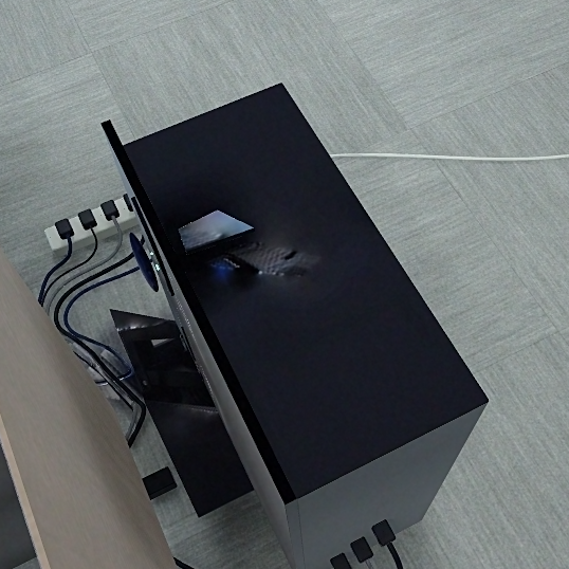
- Pick the nearer of the thin rectangular slab at pixel (208, 233) and the spot at pixel (496, 200).
= thin rectangular slab at pixel (208, 233)
- Which is at a greater distance from the camera, the spot at pixel (530, 501) or the spot at pixel (423, 242)?
= spot at pixel (423, 242)
- What distance is there between the thin rectangular slab at pixel (208, 233) and the spot at pixel (496, 200)? (Unit: cm) Digits only.
= 82
- Depth reading at the spot at pixel (343, 555)? (Unit: cm) Digits only.
= 108
